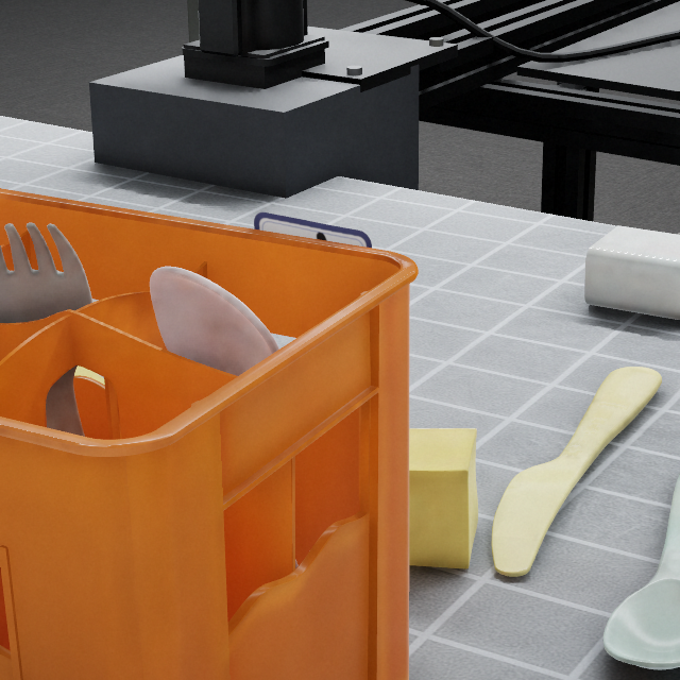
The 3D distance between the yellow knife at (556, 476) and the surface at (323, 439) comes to 15.5 cm.
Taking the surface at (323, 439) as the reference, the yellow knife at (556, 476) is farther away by 13.1 cm.
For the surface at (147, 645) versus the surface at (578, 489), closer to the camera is the surface at (147, 645).
